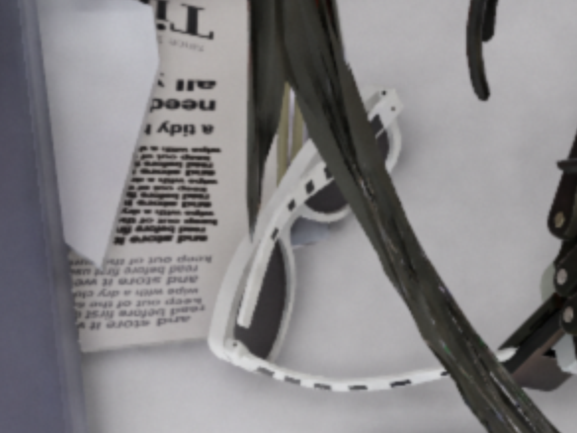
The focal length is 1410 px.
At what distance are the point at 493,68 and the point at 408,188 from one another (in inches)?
2.50

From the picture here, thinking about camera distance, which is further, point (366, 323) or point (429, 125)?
point (429, 125)

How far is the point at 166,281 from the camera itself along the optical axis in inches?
20.81

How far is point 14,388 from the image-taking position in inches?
19.12

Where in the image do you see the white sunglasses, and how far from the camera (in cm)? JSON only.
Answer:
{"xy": [246, 313], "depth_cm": 47.3}

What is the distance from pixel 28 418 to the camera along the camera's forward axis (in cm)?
47.9

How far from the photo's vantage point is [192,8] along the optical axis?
1.932 ft

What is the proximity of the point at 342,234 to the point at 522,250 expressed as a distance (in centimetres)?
6.8

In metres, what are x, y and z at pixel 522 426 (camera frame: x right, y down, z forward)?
(0.039, 0.035, 0.230)

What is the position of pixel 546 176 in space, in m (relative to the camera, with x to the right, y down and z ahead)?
(0.098, -0.015, 0.533)

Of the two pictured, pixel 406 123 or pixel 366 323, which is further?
pixel 406 123

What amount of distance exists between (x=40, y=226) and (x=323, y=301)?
0.10 m

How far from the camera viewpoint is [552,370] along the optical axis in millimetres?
452

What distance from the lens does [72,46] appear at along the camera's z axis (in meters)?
0.58

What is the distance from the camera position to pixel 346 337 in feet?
1.68

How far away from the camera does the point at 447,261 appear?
52.1 centimetres

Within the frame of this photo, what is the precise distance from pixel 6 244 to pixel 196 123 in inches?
3.62
